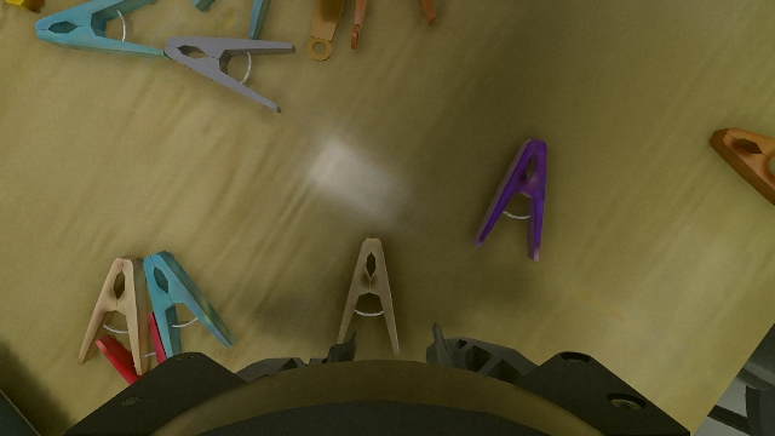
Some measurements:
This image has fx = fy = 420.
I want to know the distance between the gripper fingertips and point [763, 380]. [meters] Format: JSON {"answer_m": 0.359}
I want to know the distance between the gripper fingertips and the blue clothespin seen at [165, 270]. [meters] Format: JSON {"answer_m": 0.113}
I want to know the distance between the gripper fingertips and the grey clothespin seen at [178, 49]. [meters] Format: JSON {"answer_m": 0.155}
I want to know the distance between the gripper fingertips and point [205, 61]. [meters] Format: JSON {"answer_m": 0.143}
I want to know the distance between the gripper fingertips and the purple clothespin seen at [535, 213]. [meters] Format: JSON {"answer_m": 0.094}
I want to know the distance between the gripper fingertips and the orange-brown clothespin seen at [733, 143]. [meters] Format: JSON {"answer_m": 0.181}
